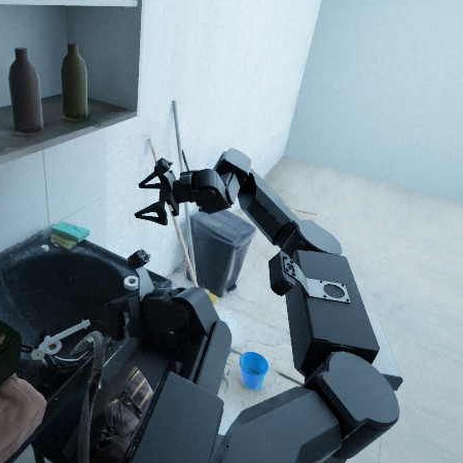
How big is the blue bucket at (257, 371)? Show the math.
Physical span ≈ 18.8 cm
Opposite edges: (254, 351), (254, 389)
Span in pixels = 389 - 351 = 38 px
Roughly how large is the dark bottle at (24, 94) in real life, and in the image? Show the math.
Physical span ≈ 18.4 cm
Opposite edges: (21, 47), (28, 133)
Span in pixels = √((28 - 21)² + (133 - 47)²) = 86 px
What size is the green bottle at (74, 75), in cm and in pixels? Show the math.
Physical span ≈ 18.4 cm
Opposite edges: (74, 43), (74, 119)
Span in pixels = 119 - 43 = 76 px
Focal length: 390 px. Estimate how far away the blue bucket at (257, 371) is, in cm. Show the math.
Distance = focal length · physical span / span in pixels = 390 · 18.8 / 38 = 192.9 cm
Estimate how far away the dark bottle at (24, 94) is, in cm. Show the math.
Distance = focal length · physical span / span in pixels = 390 · 18.4 / 86 = 83.4 cm
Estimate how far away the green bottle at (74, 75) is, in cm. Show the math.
Distance = focal length · physical span / span in pixels = 390 · 18.4 / 76 = 94.4 cm
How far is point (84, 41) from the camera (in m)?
1.15
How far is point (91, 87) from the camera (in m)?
1.20
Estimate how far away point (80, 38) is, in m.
1.15
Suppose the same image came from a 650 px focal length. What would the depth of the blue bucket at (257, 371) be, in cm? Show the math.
Distance = focal length · physical span / span in pixels = 650 · 18.8 / 38 = 321.6 cm
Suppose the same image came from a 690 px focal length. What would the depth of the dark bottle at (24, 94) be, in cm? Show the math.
Distance = focal length · physical span / span in pixels = 690 · 18.4 / 86 = 147.6 cm
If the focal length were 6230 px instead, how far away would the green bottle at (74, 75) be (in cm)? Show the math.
Distance = focal length · physical span / span in pixels = 6230 · 18.4 / 76 = 1508.3 cm
